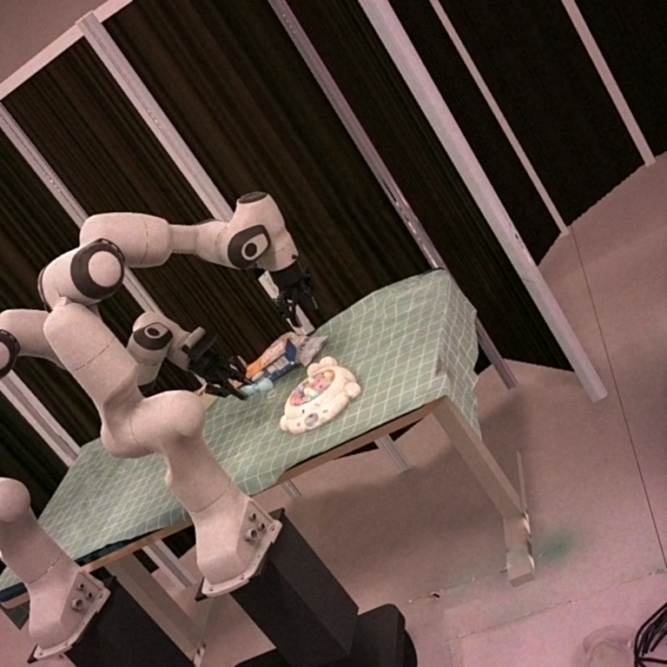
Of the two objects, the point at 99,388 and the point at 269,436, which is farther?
the point at 269,436

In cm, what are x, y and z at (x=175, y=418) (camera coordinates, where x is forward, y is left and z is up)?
(177.7, 30.2, -16.2)

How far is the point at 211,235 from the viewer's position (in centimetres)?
207.4

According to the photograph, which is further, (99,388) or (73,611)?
(73,611)

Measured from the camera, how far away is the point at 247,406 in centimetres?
260.4

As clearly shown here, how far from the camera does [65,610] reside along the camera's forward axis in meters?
2.076

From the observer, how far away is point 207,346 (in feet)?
7.675

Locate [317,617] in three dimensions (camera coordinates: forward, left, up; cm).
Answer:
(196.9, 3.4, -60.1)

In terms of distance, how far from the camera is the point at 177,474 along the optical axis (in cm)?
185.5

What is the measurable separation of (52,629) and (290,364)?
0.938m

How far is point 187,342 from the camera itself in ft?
7.605

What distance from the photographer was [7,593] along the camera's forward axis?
252.3 cm

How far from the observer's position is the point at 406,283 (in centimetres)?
263.9

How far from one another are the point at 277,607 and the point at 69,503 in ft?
3.522

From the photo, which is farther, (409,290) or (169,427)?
(409,290)

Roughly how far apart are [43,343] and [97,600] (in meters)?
0.607

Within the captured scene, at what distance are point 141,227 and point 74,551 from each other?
1053 mm

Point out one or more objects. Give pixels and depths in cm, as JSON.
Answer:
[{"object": "blue toy hammer", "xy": [267, 384], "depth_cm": 229.3}, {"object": "white mole toy", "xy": [322, 407], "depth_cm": 223.5}]
